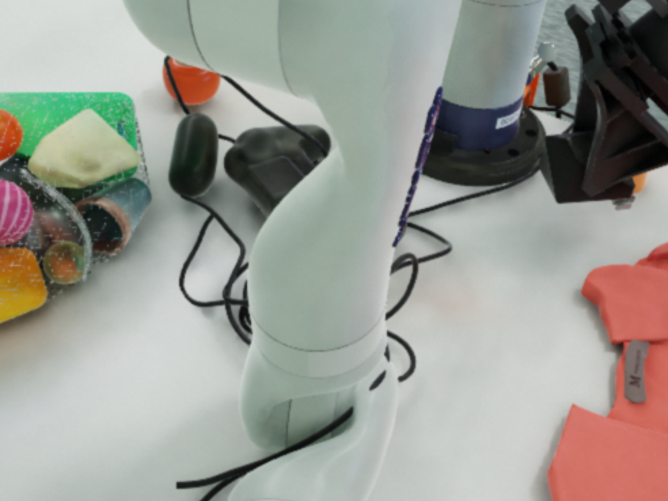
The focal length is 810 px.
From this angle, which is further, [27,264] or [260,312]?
[27,264]

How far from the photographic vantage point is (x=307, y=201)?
0.336 m

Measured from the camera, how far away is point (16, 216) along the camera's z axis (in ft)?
1.872

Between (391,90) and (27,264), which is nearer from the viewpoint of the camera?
(391,90)

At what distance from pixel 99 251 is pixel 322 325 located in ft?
1.053

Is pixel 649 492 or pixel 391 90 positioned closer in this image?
pixel 391 90

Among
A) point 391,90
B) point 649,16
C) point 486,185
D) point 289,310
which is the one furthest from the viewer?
point 486,185

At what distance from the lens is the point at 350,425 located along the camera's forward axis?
0.464 meters

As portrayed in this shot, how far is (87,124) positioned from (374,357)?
0.345 m

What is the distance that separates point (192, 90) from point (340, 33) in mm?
574

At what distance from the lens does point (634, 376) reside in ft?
1.860

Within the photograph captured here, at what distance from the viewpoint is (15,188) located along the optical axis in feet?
1.894

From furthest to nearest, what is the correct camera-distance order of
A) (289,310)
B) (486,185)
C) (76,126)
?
(486,185) → (76,126) → (289,310)

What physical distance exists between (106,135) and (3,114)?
76 mm

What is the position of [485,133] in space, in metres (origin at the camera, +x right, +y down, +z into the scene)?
(0.138, -0.107, 0.730)

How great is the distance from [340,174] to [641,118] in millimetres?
340

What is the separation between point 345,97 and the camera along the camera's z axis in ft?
0.811

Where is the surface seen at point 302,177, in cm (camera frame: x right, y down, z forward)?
(-2.6, -6.0, 65.7)

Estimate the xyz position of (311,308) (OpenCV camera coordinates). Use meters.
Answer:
(-0.010, 0.027, 0.370)

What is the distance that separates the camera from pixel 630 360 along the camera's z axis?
57.5 cm

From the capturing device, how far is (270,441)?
0.489m

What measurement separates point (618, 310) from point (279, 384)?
30.0 cm

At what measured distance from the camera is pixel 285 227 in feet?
1.153
